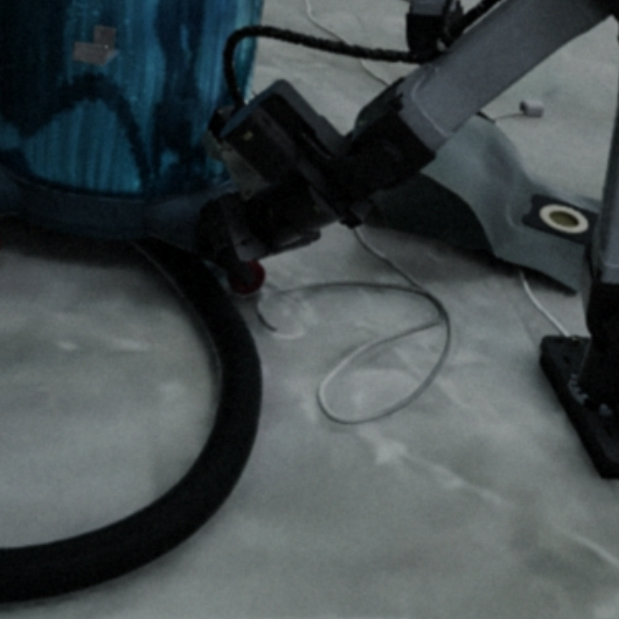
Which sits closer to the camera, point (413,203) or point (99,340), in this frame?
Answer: Point (99,340).
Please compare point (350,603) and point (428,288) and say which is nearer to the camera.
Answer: Point (350,603).
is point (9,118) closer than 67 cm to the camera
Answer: No.
